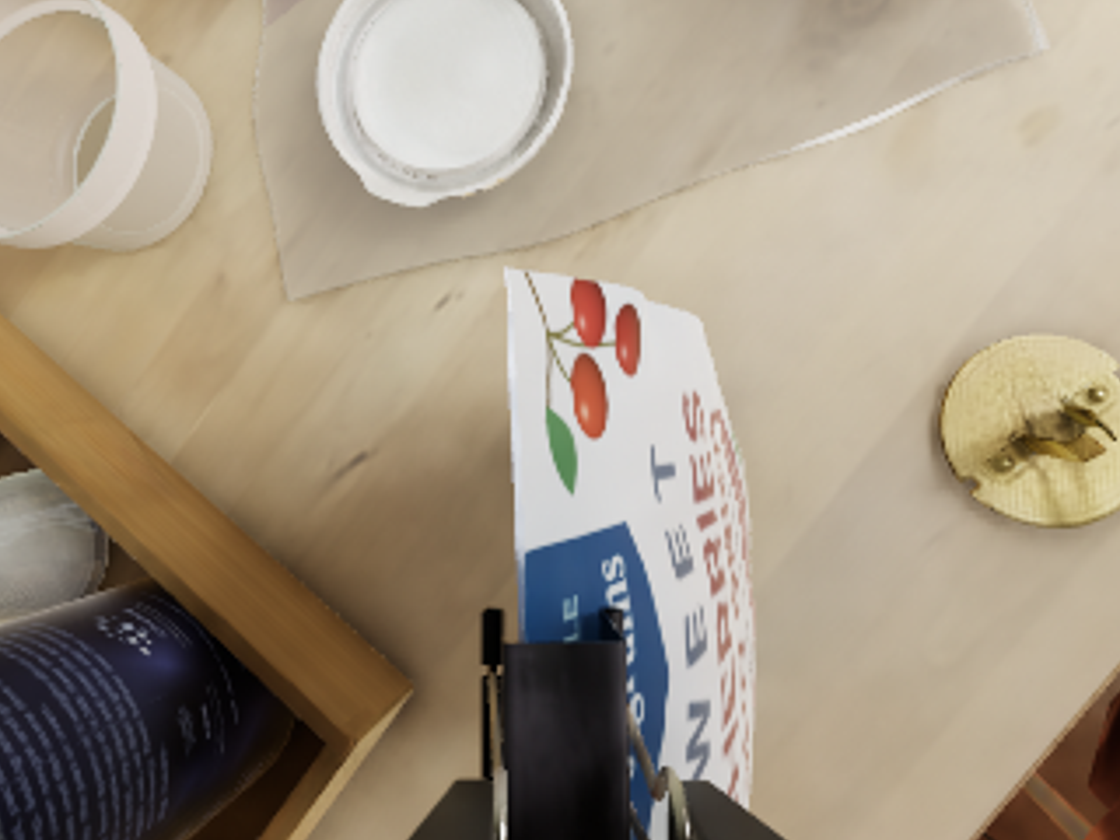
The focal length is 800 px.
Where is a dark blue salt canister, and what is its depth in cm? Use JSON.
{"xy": [47, 824], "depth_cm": 17.6}
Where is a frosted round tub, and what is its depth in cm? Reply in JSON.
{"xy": [99, 127], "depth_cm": 33.9}
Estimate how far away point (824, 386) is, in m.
0.265
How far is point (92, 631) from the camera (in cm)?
22.5
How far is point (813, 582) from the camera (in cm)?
26.0
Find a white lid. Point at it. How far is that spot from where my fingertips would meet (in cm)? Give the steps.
Where the fingertips would meet: pixel (572, 829), depth: about 8.2 cm
White lid: pixel (460, 96), depth: about 28.7 cm
Ahead = object depth - fingertip depth = 28.7 - 8.2 = 20.5 cm
Right of the fingertips: about -2.1 cm
Down from the fingertips: about -13.8 cm
Distance = sqrt(ahead^2 + right^2 + down^2) = sqrt(20.5^2 + (-2.1)^2 + (-13.8)^2) = 24.8 cm
